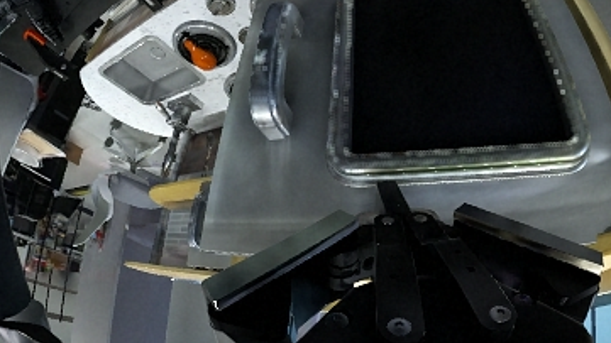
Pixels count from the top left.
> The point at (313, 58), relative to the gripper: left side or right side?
left
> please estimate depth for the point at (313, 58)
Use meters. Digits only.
0.234
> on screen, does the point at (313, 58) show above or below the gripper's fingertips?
above
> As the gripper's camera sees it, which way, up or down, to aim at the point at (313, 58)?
up
